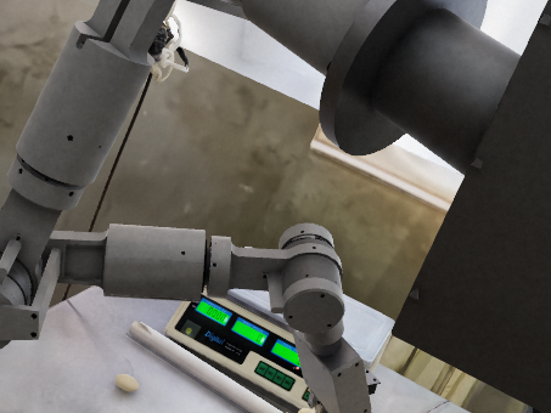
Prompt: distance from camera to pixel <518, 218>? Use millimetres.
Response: 549 mm, roughly.

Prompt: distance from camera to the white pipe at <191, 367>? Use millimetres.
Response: 1459 mm, roughly.

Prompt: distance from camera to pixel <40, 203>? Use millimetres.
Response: 743 mm, roughly.

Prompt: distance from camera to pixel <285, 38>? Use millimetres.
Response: 670 mm, roughly.

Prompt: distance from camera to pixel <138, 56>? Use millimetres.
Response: 713 mm, roughly.

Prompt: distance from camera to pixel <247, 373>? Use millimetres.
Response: 1501 mm, roughly.

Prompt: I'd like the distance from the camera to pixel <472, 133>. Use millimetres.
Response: The depth is 575 mm.

